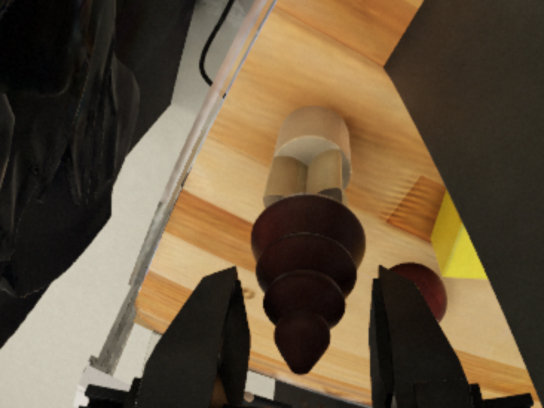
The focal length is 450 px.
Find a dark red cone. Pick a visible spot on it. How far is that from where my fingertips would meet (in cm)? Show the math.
Where the fingertips would meet: at (311, 302), depth: about 11.8 cm
Dark red cone: at (309, 250), depth: about 11.0 cm
Ahead = object depth - fingertip depth = 11.0 - 11.8 = -0.8 cm
Right of the fingertips: about 0.0 cm
Down from the fingertips: about -1.7 cm
Straight-line distance = sqrt(ahead^2 + right^2 + down^2) = sqrt((-0.8)^2 + 0.0^2 + (-1.7)^2) = 1.9 cm
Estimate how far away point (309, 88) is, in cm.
17.6
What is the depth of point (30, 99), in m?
0.20
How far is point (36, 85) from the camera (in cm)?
19.9
